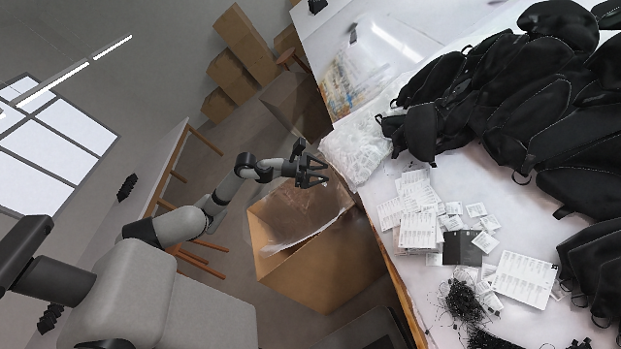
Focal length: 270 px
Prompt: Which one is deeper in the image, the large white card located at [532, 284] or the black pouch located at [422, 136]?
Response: the black pouch

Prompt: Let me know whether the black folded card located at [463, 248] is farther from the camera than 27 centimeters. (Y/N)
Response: Y

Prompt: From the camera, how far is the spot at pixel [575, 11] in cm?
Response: 69.0 centimeters

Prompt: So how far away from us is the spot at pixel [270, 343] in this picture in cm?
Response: 169.4 centimeters

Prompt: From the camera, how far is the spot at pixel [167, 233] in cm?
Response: 62.8 centimeters

